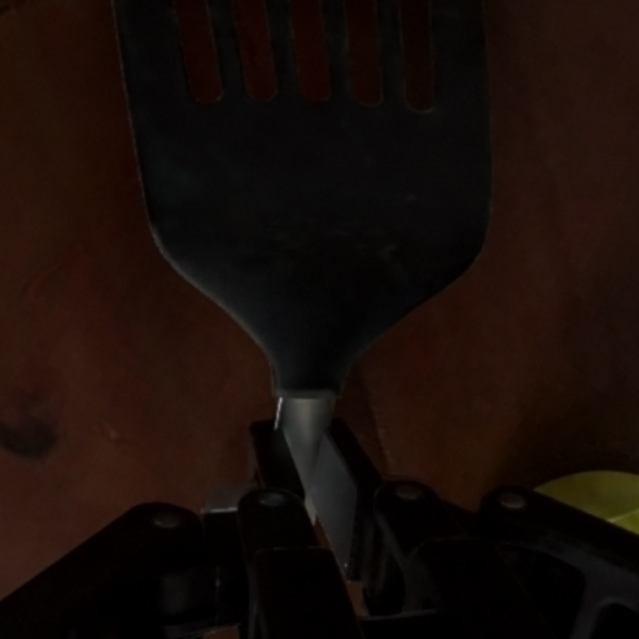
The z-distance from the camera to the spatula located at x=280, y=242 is 13.4 cm.
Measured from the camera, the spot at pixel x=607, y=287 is 22.8 cm away.
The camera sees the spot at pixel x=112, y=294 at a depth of 19.7 cm.
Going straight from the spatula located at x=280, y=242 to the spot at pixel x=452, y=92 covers 5.1 cm.
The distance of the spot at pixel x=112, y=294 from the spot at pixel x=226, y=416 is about 4.9 cm.
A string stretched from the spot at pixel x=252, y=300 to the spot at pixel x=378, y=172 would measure 3.4 cm.
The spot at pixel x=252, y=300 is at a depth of 13.9 cm.
